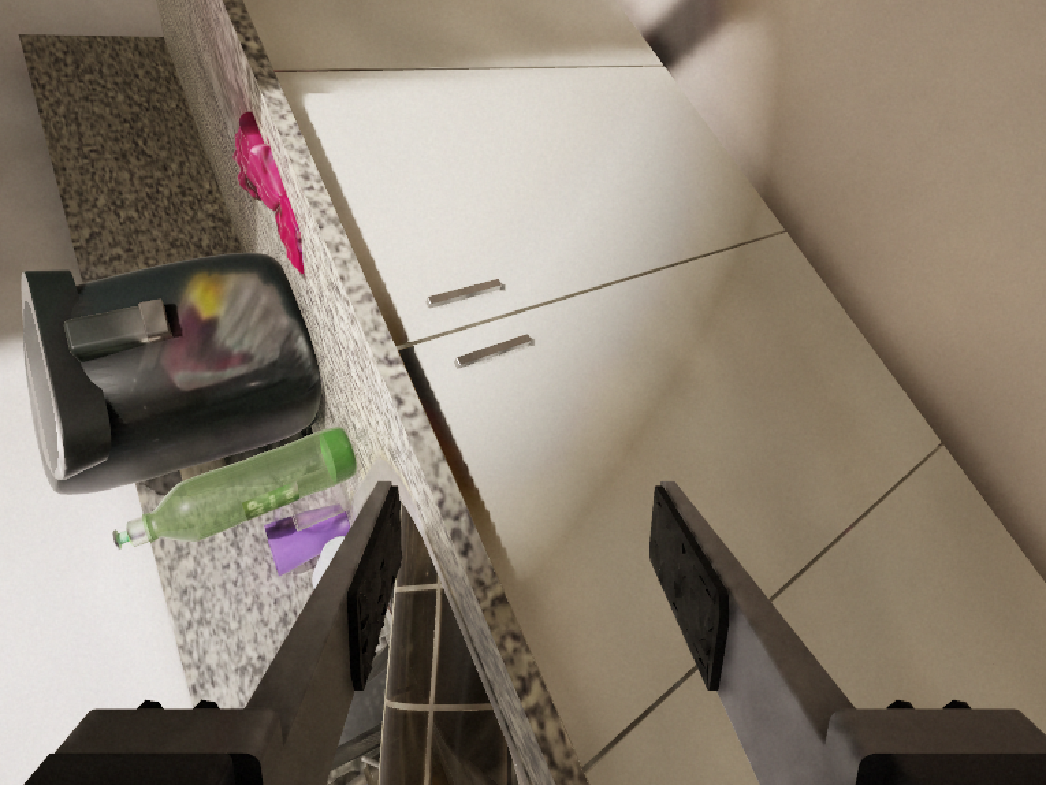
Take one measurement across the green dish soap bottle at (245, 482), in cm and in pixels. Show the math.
Physical size: about 7.9 cm
Opposite edges: (237, 462), (259, 516)
Size in the image = sqrt((259 - 237)^2 + (516 - 462)^2) = 58 px
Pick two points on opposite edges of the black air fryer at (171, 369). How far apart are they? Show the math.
Physical size: about 31.5 cm
Opposite edges: (162, 264), (181, 469)
Size in the image = sqrt((181 - 162)^2 + (469 - 264)^2) = 206 px
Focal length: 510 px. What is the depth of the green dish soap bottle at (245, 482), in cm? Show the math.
Depth = focal length * physical size / size in the image = 510 * 7.9 / 58 = 69.5 cm
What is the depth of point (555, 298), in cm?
67.0
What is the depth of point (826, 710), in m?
0.077
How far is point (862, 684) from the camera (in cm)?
57.3
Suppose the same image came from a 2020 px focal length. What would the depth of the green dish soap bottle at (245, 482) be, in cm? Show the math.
Depth = focal length * physical size / size in the image = 2020 * 7.9 / 58 = 275.1 cm
